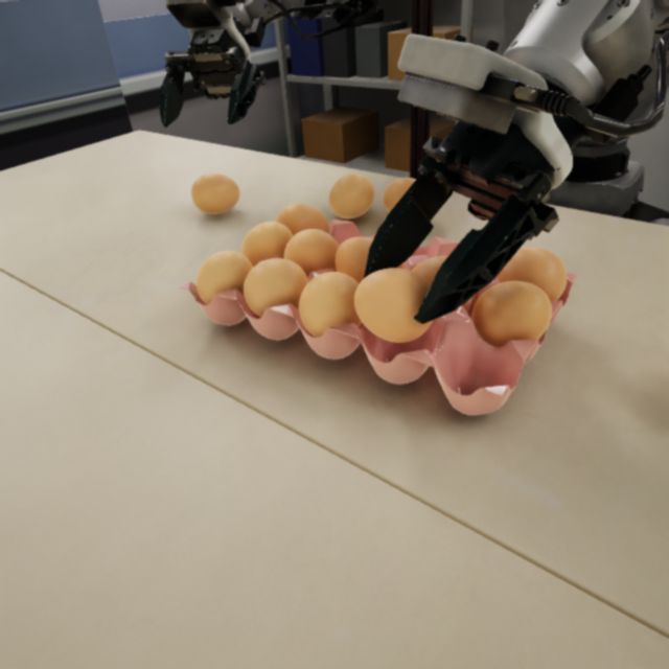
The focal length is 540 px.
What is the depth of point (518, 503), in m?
0.259
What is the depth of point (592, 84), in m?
0.263
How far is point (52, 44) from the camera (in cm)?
135.0
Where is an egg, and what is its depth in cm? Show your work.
Position in the image: (381, 313)
Edge pixels: (390, 268), (395, 342)
Apparent size = sqrt((395 - 390)^2 + (342 - 268)^2) = 74 px
Real size: about 4.1 cm
Distance = focal length * real size / apparent size = 540 * 4.1 / 74 = 29.9 cm
